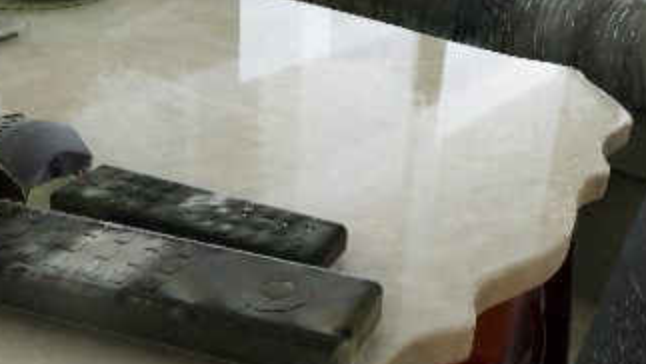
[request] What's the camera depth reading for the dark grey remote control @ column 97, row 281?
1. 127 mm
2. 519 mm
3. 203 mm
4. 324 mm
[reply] 4. 324 mm
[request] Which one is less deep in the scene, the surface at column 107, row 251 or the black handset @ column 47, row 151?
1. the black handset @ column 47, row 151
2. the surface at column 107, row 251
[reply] 2. the surface at column 107, row 251
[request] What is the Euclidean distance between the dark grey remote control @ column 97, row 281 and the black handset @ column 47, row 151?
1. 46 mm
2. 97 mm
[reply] 2. 97 mm
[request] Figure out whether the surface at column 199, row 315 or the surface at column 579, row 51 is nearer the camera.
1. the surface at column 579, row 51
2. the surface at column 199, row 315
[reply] 2. the surface at column 199, row 315
